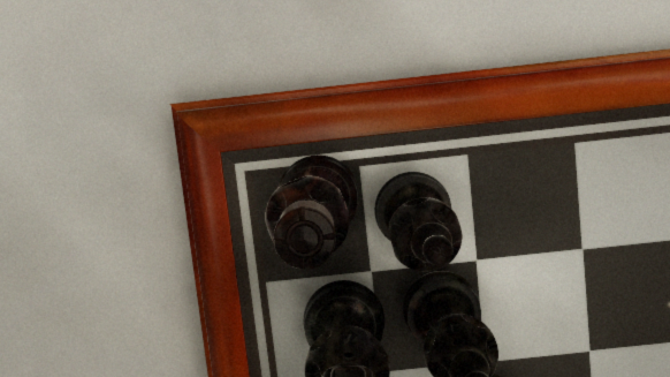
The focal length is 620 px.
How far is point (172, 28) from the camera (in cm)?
23.9
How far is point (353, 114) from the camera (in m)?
0.223
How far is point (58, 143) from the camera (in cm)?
24.4
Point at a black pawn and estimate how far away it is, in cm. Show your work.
Pixel: (465, 354)
Edge pixels: (423, 350), (486, 325)
Size in pixels = √((486 - 423)² + (350 - 325)²) = 68 px
Actual size ≈ 2.1 cm
Distance = focal length × actual size / size in pixels = 620 × 2.1 / 68 = 19.1 cm
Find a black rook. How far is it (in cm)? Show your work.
Pixel: (320, 200)
Edge pixels: (273, 192), (348, 230)
Size in pixels = √((348 - 273)² + (230 - 192)²) = 84 px
Actual size ≈ 2.4 cm
Distance = focal length × actual size / size in pixels = 620 × 2.4 / 84 = 17.7 cm
